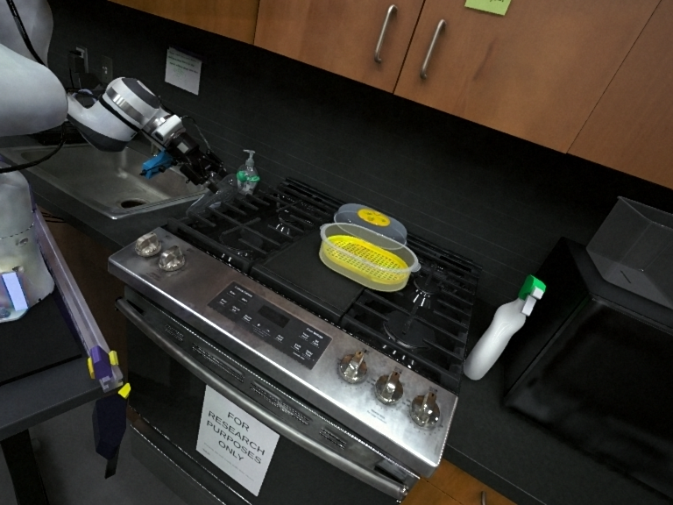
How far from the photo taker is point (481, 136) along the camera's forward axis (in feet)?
3.164

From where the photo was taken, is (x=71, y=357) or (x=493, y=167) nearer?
(x=71, y=357)

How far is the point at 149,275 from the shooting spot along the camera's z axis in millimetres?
701

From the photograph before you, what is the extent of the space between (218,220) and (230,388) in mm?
481

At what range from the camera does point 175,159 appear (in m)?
0.874

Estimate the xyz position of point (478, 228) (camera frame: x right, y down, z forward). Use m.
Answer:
(0.445, -0.075, 1.052)

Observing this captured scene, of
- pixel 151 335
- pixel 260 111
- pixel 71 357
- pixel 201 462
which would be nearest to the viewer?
pixel 71 357

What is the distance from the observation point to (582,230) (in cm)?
93.8

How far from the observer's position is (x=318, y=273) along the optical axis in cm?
80.4

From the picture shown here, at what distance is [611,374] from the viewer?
60.8cm

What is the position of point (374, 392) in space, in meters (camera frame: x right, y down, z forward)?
(0.067, 0.245, 0.592)

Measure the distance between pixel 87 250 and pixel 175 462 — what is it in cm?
68.1

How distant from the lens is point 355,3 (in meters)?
0.721

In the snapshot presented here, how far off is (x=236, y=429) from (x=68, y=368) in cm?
39.9

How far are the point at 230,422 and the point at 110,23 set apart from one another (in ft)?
5.326

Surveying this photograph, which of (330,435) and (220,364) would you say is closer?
(330,435)

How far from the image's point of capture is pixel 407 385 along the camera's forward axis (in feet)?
2.021
